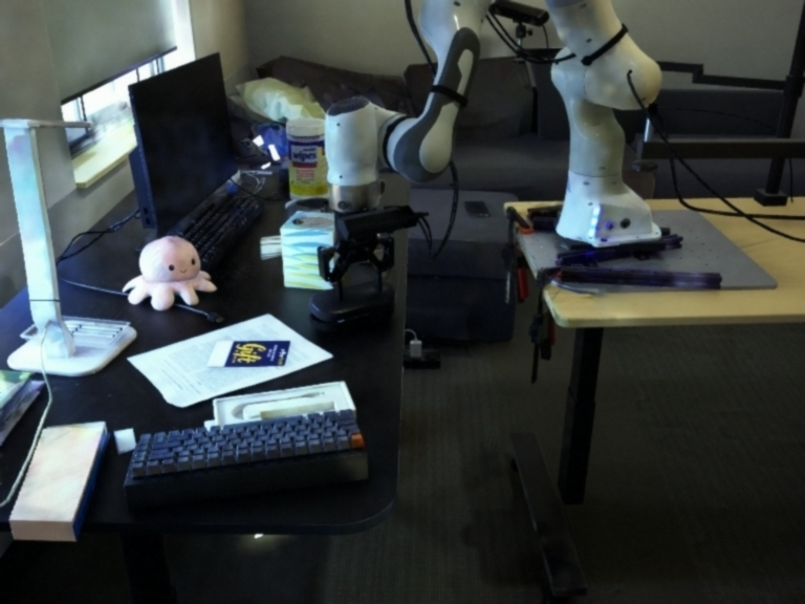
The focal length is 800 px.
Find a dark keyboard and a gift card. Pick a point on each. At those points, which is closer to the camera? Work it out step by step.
Dark keyboard: at (180, 456), depth ≈ 105.0 cm
Gift card: at (224, 353), depth ≈ 139.3 cm
Depths: 105.0 < 139.3
Closer to the camera: dark keyboard
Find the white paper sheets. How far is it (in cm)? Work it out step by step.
Position in the image: (168, 369)
Opposite edges: (152, 383), (301, 336)
Span in the image = √((301 − 152)² + (383 − 336)²) = 156 px
Actual span ≈ 27.7 cm
Depth = focal length × actual span / span in the image = 800 × 27.7 / 156 = 142.1 cm
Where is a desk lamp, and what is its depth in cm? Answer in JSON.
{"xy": [40, 262], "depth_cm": 130.0}
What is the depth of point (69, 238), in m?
2.145
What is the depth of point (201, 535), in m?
2.042
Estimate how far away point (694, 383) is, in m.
2.714
